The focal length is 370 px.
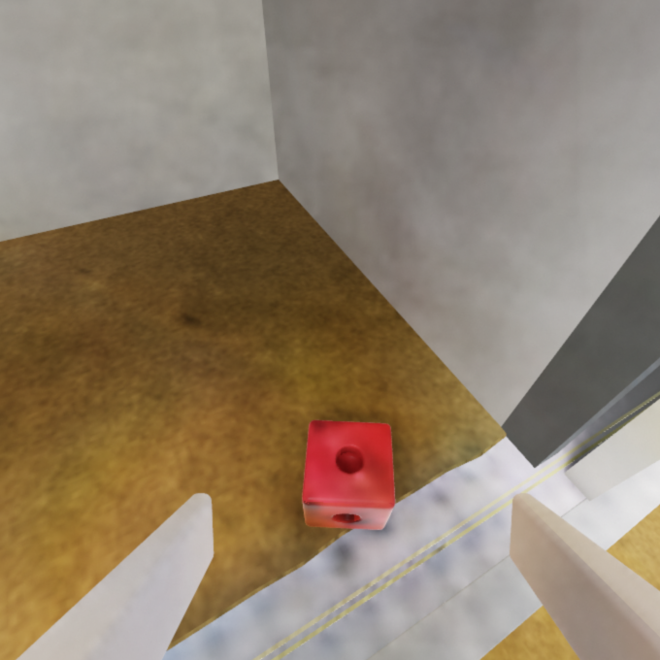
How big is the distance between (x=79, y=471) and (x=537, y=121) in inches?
9.13

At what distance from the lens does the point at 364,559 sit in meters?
0.149

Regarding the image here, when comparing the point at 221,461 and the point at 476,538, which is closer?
the point at 476,538

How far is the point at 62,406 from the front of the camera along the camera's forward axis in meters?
0.195

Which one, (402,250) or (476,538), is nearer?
(476,538)

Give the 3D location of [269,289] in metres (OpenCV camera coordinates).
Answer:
(-0.041, -0.026, 0.259)

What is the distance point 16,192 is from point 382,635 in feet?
1.146

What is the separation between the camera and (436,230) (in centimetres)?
18.7

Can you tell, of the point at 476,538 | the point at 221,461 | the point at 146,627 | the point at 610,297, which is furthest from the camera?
the point at 221,461

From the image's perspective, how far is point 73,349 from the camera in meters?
0.221

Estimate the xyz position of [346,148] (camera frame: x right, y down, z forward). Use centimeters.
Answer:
(1.0, -11.0, 23.7)

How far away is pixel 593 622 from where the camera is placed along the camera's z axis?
0.061 metres

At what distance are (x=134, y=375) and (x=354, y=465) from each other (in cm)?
13.7

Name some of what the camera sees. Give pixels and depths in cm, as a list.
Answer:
- red block (357, 484): 13.5 cm

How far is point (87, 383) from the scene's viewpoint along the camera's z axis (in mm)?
205

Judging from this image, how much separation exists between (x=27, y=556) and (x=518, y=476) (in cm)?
21.6

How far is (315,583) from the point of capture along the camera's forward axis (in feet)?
0.471

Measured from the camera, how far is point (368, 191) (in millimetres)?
231
